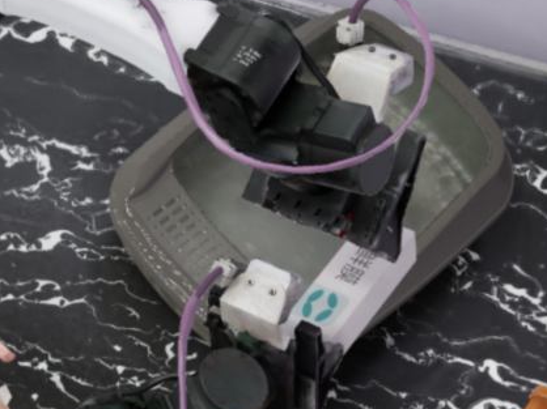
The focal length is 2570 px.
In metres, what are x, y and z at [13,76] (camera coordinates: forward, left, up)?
(2.450, 0.247, 0.122)

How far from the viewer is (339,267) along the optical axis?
2219mm

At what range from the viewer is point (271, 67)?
1941 mm

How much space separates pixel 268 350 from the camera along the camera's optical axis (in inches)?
81.42

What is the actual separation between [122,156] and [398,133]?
56.5cm

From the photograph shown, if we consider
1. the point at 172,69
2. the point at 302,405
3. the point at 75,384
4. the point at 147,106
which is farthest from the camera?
the point at 147,106

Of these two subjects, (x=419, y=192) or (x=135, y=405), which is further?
(x=419, y=192)

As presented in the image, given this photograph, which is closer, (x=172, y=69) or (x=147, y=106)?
(x=172, y=69)

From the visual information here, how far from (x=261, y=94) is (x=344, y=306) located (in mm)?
313

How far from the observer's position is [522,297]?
8.024 feet

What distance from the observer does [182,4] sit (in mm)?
1960

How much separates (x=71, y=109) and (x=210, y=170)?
0.474 ft

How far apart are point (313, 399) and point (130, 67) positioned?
50.7 cm

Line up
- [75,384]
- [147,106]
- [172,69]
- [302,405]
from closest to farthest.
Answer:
1. [172,69]
2. [302,405]
3. [75,384]
4. [147,106]

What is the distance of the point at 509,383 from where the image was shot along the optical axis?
7.870 feet

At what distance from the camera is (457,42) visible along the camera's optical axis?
8.557 feet

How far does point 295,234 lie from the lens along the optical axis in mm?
2426

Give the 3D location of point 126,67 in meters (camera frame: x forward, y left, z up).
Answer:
(2.480, 0.142, 0.132)

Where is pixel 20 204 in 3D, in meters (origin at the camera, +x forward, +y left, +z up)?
(2.387, 0.235, 0.000)

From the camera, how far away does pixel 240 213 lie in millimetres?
2425

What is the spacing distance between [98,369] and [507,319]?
395mm

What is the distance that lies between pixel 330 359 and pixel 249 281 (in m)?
0.16

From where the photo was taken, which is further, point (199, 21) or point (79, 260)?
point (79, 260)
